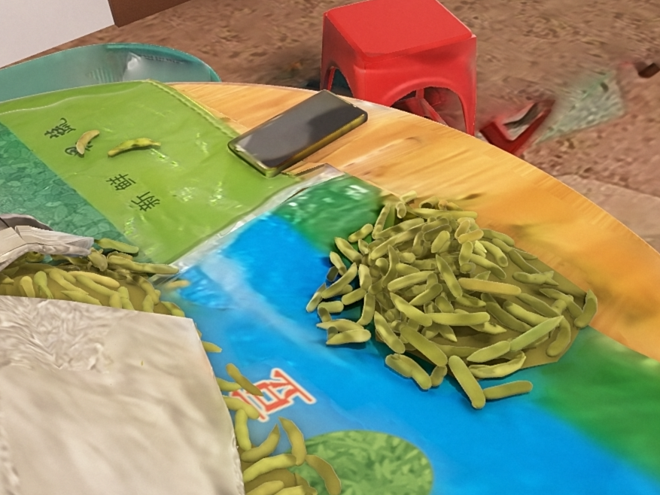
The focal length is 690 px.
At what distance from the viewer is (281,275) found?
2.129 ft

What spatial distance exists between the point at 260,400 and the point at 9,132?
51.3 cm

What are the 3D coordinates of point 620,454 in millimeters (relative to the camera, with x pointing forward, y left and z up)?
(512, -213, -152)

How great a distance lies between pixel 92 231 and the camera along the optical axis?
2.318ft

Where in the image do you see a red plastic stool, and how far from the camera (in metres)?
(399,47), 1.476 metres

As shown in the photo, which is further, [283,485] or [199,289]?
[199,289]

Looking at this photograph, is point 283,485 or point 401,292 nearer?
point 283,485

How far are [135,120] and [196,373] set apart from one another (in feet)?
1.380

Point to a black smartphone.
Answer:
(288, 130)

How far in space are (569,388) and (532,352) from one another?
40mm

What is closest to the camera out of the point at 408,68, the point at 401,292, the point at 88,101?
the point at 401,292

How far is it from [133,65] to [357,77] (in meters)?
0.499

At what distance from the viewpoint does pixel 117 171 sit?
77.7 cm

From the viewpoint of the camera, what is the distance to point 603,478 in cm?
50.0

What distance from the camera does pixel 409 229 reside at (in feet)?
2.104

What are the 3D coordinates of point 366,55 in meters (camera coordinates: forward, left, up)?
(1.459, -0.078, 0.407)

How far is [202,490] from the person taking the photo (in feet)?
1.528

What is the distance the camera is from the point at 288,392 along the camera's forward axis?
1.831ft

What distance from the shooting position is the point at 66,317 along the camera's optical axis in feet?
1.762
